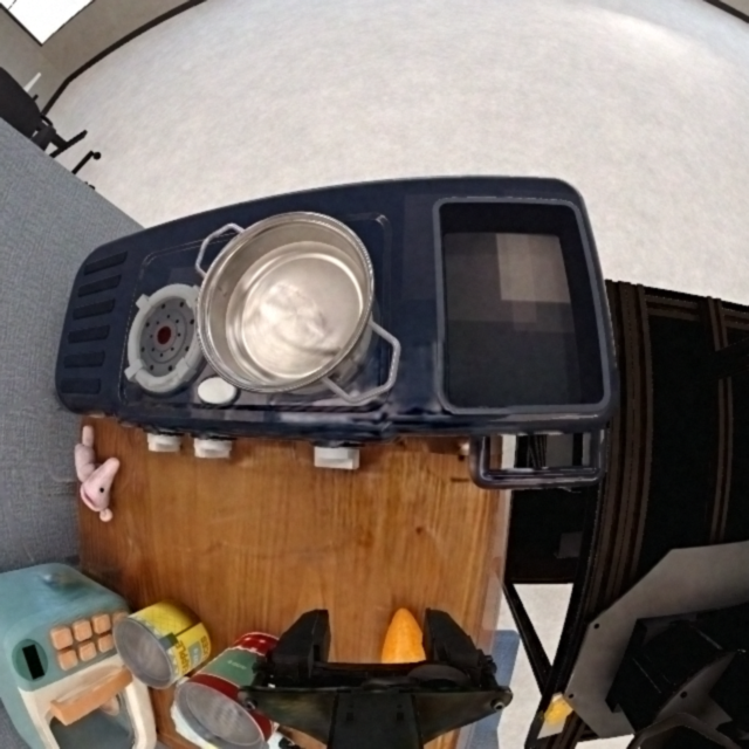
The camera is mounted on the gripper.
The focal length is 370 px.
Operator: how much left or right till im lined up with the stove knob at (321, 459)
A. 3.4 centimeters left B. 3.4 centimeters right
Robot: A
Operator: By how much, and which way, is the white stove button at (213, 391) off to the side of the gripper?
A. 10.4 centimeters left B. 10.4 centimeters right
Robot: A
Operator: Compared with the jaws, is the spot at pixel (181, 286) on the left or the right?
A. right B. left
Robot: B
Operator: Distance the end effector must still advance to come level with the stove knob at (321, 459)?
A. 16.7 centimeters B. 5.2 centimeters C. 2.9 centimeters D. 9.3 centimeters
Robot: B
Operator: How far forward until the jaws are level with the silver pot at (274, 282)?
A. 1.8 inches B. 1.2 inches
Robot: B
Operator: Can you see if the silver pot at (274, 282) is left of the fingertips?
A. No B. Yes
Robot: B
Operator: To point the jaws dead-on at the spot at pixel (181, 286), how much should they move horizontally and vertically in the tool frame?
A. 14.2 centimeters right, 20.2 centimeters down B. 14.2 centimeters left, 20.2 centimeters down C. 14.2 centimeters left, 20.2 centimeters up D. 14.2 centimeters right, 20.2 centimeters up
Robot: C
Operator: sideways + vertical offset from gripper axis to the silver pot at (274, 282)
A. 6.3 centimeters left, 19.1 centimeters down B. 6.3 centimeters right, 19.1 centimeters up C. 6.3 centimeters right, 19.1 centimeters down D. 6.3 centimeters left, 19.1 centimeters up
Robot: D
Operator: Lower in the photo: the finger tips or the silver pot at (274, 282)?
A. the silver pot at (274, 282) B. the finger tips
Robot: B
